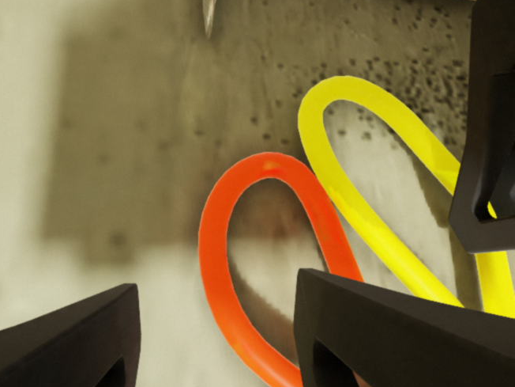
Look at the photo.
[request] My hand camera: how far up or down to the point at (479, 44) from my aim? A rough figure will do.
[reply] up: 5 cm
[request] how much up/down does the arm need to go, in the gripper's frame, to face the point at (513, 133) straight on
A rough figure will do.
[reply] up: 3 cm
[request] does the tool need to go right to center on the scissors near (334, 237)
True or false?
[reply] true
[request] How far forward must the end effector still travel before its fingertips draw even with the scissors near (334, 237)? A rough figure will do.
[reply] 5 cm
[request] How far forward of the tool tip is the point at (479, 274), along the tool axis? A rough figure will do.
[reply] 5 cm
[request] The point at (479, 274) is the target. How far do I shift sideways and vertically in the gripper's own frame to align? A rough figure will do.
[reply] right: 9 cm; down: 2 cm
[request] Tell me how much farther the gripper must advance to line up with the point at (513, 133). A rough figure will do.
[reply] 4 cm
